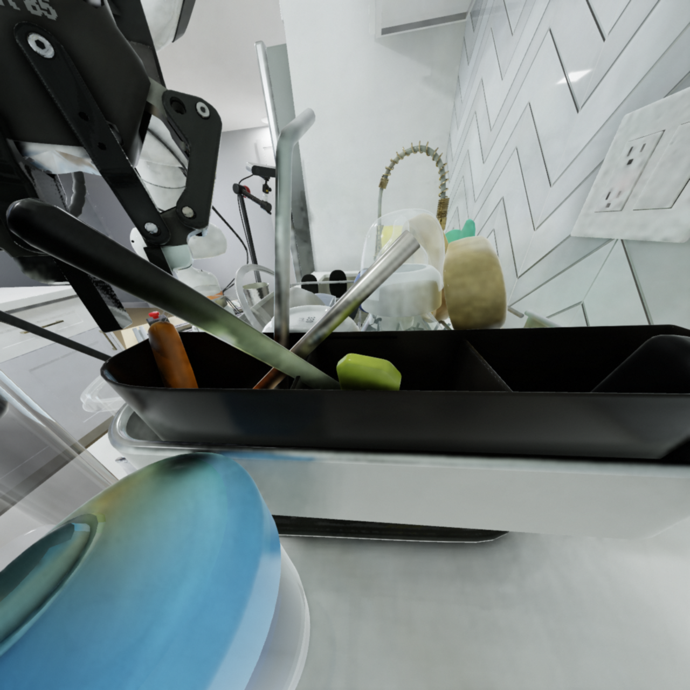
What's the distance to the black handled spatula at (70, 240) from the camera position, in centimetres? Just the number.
5.5

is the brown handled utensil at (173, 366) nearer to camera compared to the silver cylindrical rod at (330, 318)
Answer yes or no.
no

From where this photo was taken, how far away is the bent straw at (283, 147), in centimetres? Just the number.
10.5

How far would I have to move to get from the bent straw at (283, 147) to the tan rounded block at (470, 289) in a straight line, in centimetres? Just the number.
12.1

